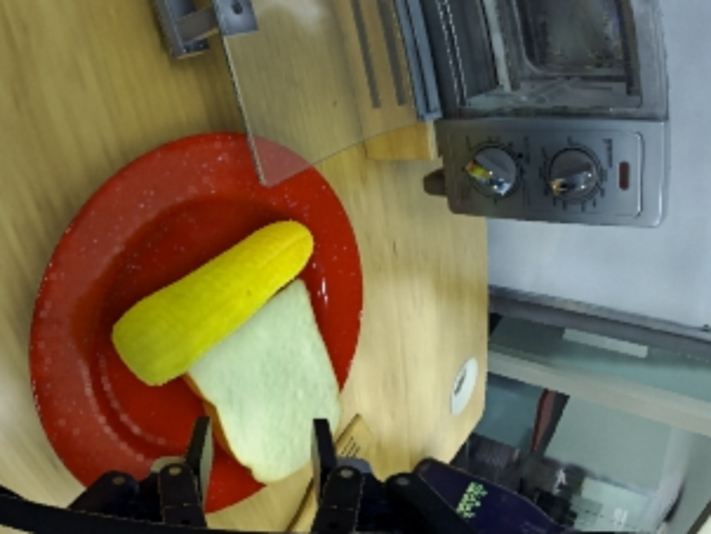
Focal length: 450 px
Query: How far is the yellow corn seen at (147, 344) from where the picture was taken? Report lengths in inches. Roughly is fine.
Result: Approximately 8 inches
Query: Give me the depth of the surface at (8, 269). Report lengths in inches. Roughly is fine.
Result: Approximately 7 inches
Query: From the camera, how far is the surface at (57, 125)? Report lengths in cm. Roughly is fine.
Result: Approximately 18 centimeters
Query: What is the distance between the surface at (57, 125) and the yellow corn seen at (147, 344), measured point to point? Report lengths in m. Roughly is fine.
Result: Approximately 0.12 meters
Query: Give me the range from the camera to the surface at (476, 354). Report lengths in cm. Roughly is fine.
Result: Approximately 68 centimeters
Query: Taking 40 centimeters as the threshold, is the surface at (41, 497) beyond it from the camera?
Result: No
